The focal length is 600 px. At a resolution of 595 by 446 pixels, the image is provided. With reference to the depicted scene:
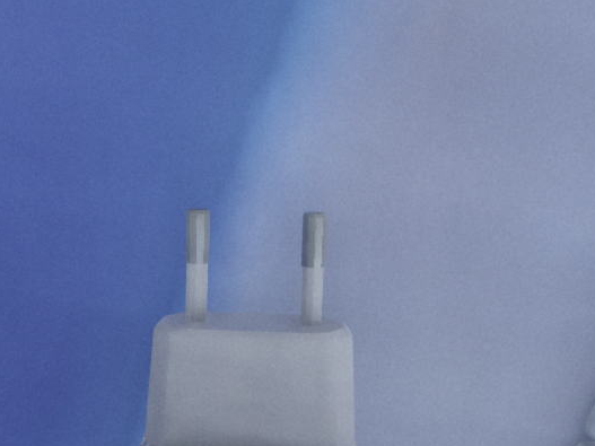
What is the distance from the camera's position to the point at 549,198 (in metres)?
0.181

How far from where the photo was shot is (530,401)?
19.5 cm

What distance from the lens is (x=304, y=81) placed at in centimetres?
14.1

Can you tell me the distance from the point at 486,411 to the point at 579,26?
0.115 m

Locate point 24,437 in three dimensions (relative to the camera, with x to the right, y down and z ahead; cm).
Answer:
(-6.1, 4.8, 13.0)

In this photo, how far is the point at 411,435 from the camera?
17.8 centimetres

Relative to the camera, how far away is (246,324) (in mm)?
98

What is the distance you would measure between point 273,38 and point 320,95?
1.7 centimetres

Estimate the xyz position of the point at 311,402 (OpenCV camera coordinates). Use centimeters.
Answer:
(0.2, 2.8, 9.5)

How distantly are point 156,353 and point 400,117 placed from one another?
9.0 centimetres

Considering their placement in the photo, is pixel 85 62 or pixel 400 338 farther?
pixel 400 338

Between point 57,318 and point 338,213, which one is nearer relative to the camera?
point 57,318

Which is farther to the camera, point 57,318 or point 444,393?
point 444,393

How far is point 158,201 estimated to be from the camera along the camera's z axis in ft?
0.433

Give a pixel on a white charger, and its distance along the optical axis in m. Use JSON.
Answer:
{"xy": [200, 388], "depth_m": 0.094}

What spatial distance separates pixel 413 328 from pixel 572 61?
0.086 m

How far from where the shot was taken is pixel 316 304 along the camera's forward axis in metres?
0.099

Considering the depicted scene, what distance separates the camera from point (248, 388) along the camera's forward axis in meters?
0.094
